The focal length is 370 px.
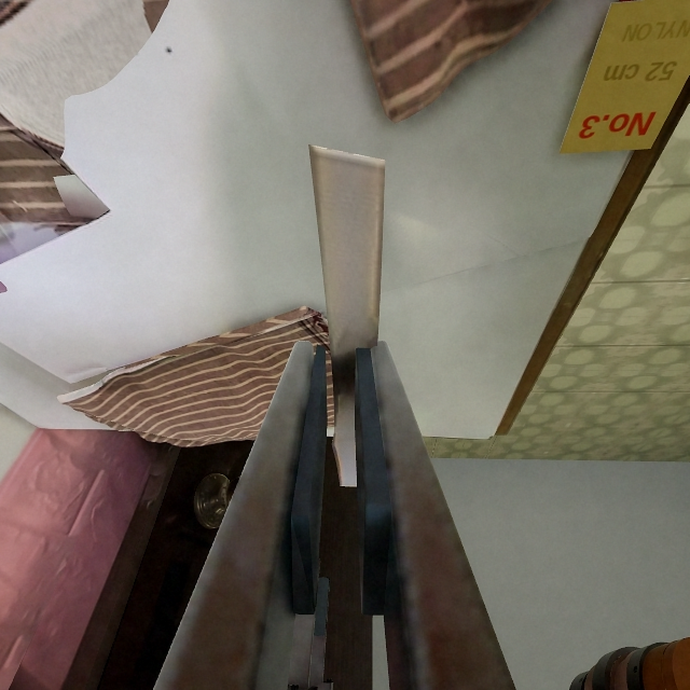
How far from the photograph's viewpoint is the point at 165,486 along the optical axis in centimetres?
45.4

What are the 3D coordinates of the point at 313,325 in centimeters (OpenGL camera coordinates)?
(-1.8, 1.1, -21.4)

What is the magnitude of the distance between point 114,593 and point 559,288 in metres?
0.475

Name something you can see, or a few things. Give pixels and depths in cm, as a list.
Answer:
- narrow paper strip (336, 196): 5.4 cm

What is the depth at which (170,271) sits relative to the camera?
196mm

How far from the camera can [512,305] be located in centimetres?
20.5

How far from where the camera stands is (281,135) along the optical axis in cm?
14.2

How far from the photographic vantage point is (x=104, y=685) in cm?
34.4

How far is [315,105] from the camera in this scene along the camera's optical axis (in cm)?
13.3

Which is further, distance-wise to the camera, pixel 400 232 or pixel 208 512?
pixel 208 512

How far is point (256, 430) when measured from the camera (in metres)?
0.313

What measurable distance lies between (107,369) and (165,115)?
19.7cm

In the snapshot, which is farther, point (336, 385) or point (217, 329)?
point (217, 329)

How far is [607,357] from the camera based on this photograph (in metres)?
1.411

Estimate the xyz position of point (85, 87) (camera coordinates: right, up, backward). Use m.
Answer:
(-0.092, 0.091, -0.133)

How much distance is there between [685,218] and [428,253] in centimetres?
118.8

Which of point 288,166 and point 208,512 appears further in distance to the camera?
point 208,512

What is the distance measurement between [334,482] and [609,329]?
1103 mm
